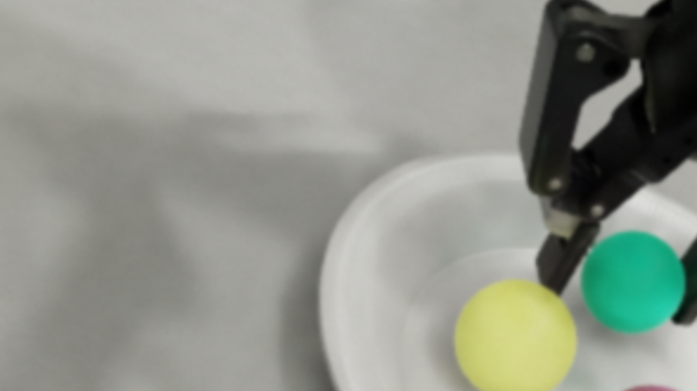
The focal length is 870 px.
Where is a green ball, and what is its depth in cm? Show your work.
Pixel: (617, 295)
Opposite edges: (580, 281), (684, 281)
Apparent size = 684 − 580 = 104 px
True size ≈ 3.8 cm
Distance from the camera = focal length × true size / apparent size = 870 × 3.8 / 104 = 31.8 cm
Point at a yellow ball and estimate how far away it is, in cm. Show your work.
Pixel: (518, 337)
Opposite edges: (455, 341), (575, 341)
Apparent size = 575 − 455 = 120 px
True size ≈ 3.8 cm
Distance from the camera = focal length × true size / apparent size = 870 × 3.8 / 120 = 27.6 cm
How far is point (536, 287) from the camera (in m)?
0.28
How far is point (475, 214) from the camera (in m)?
0.34
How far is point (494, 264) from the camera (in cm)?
34.6
